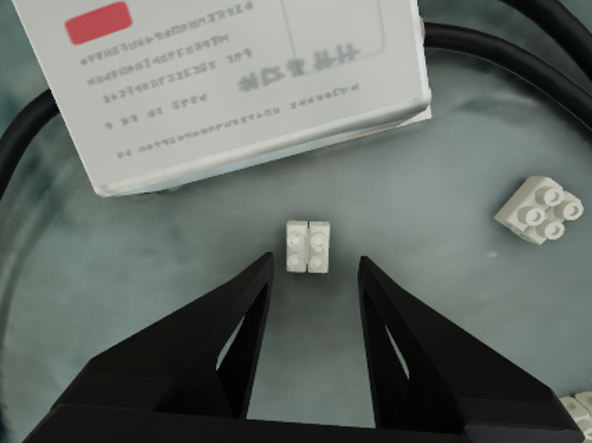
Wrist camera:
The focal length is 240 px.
**Question:** Estimate depth: the spot at (x=277, y=222). Round it.
**Answer:** roughly 12 cm

**Question:** Distance of the white connector @ (x=312, y=254) from the lens? Round it.
**Answer:** roughly 11 cm

**Question:** Can you tell if the spot at (x=581, y=169) is more than 20 cm away from the camera? Reply YES or NO.
**Answer:** NO

**Question:** Range to the spot at (x=438, y=122)? Round it.
**Answer:** roughly 11 cm

